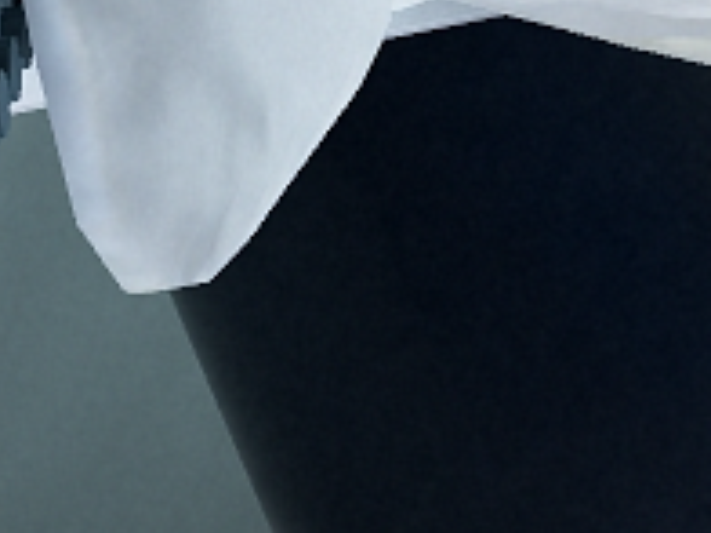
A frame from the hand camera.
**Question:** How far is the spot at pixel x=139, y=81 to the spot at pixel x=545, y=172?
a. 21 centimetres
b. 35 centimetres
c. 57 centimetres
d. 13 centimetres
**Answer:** b

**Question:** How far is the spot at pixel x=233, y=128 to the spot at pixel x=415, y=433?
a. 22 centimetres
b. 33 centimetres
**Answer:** b

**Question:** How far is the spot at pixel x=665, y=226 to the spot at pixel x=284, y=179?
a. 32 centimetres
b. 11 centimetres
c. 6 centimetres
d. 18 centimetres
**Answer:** a

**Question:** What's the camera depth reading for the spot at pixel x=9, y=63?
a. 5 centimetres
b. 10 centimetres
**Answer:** b

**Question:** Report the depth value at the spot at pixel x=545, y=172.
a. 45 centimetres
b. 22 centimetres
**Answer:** a

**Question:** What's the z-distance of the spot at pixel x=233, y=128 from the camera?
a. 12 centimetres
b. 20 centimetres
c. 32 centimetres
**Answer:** a

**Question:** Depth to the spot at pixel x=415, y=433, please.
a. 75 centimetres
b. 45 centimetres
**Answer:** b

